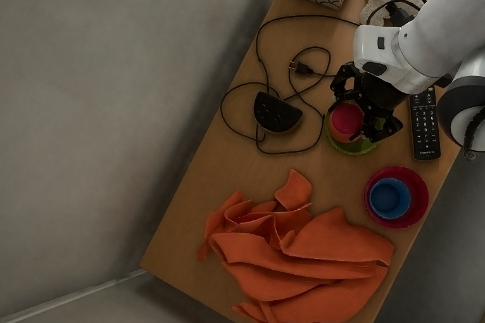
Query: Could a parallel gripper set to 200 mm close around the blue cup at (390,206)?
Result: Yes
